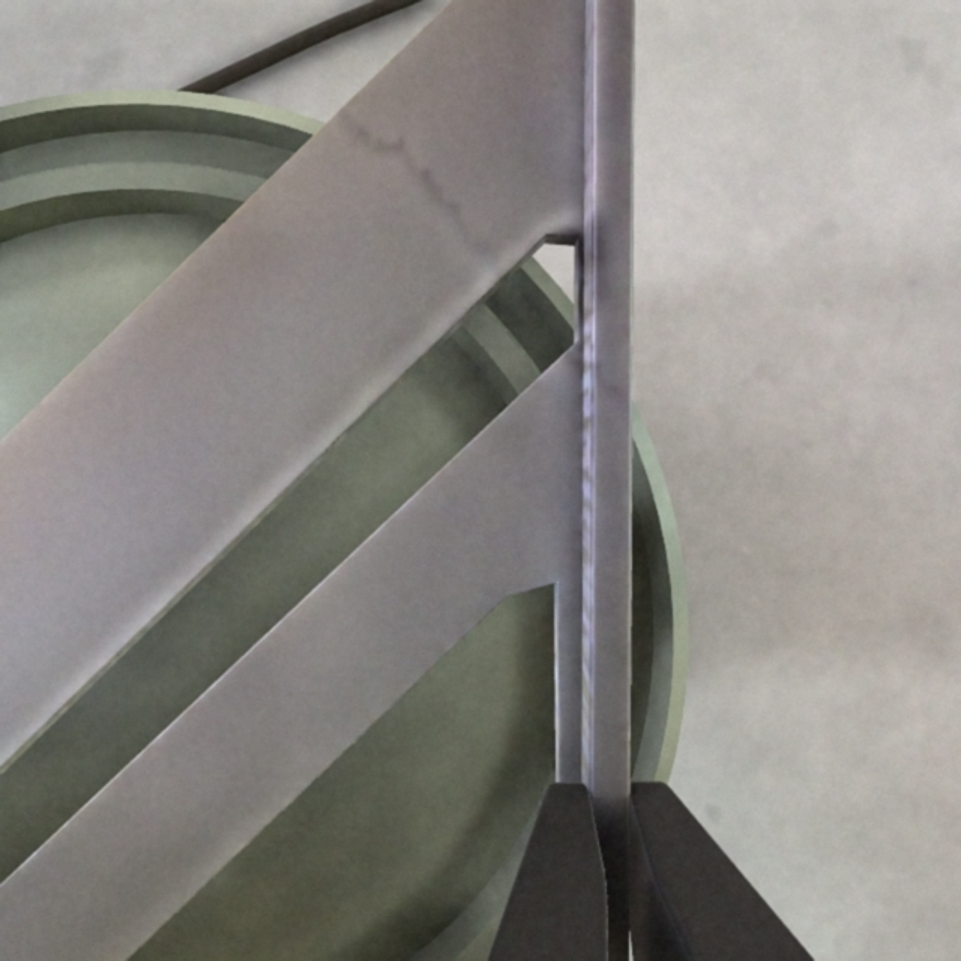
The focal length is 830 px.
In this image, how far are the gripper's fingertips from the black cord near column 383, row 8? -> roughly 34.9 cm
